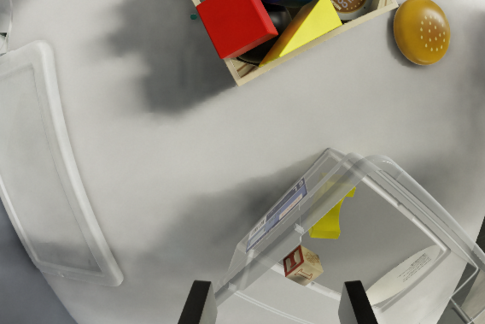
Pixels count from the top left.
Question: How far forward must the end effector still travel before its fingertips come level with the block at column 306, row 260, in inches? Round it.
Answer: 6

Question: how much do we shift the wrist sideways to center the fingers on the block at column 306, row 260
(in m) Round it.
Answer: right by 0.03

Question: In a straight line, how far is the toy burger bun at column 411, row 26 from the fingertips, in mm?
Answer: 240

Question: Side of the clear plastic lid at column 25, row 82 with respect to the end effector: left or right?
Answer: left

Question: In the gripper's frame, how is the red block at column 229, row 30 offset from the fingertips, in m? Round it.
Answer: left by 0.03, up by 0.12 and forward by 0.07

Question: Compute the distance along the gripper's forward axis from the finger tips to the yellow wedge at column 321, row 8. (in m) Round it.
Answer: 0.09

